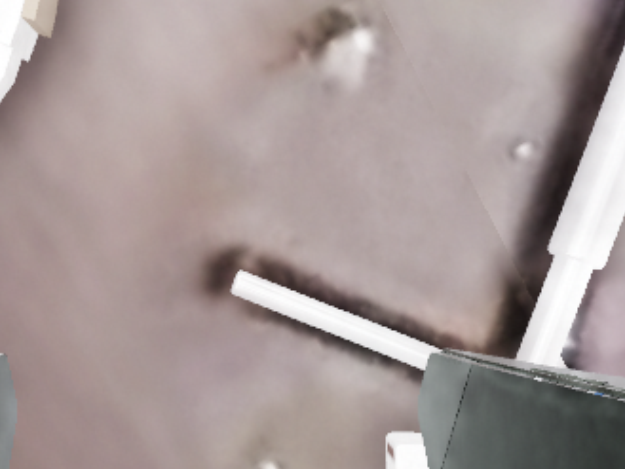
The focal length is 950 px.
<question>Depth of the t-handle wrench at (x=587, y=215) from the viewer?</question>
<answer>~9.8 inches</answer>
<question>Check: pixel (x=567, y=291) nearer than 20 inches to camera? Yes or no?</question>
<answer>yes</answer>
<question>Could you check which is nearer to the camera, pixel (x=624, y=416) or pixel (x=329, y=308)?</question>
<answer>pixel (x=624, y=416)</answer>
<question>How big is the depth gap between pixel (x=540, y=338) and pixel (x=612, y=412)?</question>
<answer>~6.9 inches</answer>
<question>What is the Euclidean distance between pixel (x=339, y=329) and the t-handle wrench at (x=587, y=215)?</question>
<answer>~2.7 inches</answer>
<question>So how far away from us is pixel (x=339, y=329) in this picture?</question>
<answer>~9.9 inches</answer>
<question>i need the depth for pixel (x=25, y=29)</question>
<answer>~9.0 inches</answer>
